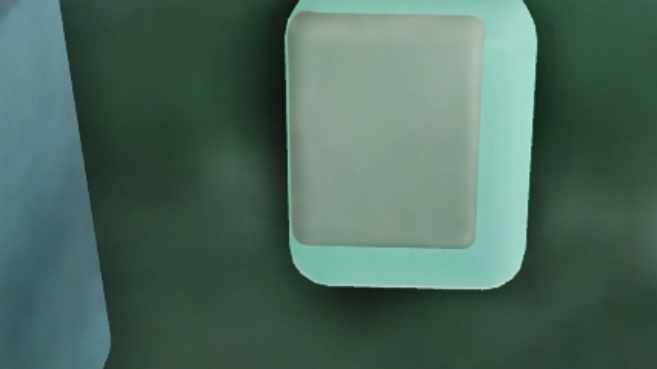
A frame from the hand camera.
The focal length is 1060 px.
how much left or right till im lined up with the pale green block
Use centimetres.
0.5 centimetres left.

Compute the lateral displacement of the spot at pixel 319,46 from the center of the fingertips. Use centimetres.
0.9 centimetres left.

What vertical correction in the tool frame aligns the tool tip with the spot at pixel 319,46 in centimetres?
0.3 centimetres up.

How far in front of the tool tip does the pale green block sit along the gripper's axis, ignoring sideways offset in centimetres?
1.4 centimetres.

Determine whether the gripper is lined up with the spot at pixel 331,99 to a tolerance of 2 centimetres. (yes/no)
Yes.

